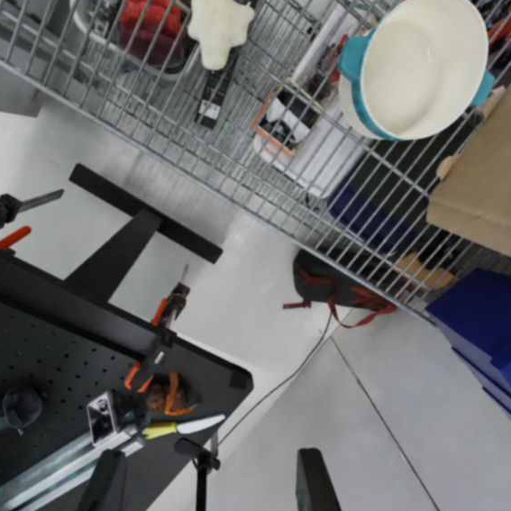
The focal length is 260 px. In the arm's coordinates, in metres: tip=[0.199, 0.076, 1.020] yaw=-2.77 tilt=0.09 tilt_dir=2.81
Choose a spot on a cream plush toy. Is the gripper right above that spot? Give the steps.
Cream plush toy: pixel (219, 13)
Where the gripper would land: (213, 178)
Offset right in the picture ≈ 0.011 m
Offset up in the picture ≈ 0.231 m
Picture right, in the arm's axes = (cos(yaw), sin(yaw)) = (cos(-2.77), sin(-2.77)) = (-0.932, -0.363)
Picture up, in the arm's axes = (-sin(yaw), cos(yaw)) = (0.363, -0.932)
Move = offset right * picture right + offset up * picture up = 0.011 * (-0.932, -0.363) + 0.231 * (0.363, -0.932) = (0.074, -0.219) m
Goal = tip + move = (0.199, 0.076) + (0.074, -0.219) = (0.273, -0.143) m
Distance to move = sqrt(0.074^2 + (-0.219)^2) = 0.231 m
Lined up (within 0.02 m)? 0.231 >= 0.02, so no
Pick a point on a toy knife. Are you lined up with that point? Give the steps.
Toy knife: pixel (168, 428)
Where the gripper would land: (213, 178)
Offset right in the picture ≈ -0.075 m
Offset up in the picture ≈ -0.289 m
Picture right, in the arm's axes = (cos(yaw), sin(yaw)) = (cos(-2.77), sin(-2.77)) = (-0.932, -0.363)
Picture up, in the arm's axes = (-sin(yaw), cos(yaw)) = (0.363, -0.932)
Move = offset right * picture right + offset up * picture up = -0.075 * (-0.932, -0.363) + (-0.289) * (0.363, -0.932) = (-0.035, 0.297) m
Goal = tip + move = (0.199, 0.076) + (-0.035, 0.297) = (0.164, 0.373) m
Distance to move = sqrt((-0.035)^2 + 0.297^2) = 0.299 m
Lined up (within 0.02 m)? 0.299 >= 0.02, so no
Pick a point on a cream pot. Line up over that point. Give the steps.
Cream pot: pixel (409, 74)
Where the gripper would land: (213, 178)
Offset right in the picture ≈ 0.230 m
Offset up in the picture ≈ 0.191 m
Picture right, in the arm's axes = (cos(yaw), sin(yaw)) = (cos(-2.77), sin(-2.77)) = (-0.932, -0.363)
Picture up, in the arm's axes = (-sin(yaw), cos(yaw)) = (0.363, -0.932)
Move = offset right * picture right + offset up * picture up = 0.230 * (-0.932, -0.363) + 0.191 * (0.363, -0.932) = (-0.145, -0.262) m
Goal = tip + move = (0.199, 0.076) + (-0.145, -0.262) = (0.054, -0.186) m
Distance to move = sqrt((-0.145)^2 + (-0.262)^2) = 0.299 m
Lined up before the move (within 0.02 m)? 0.299 >= 0.02, so no
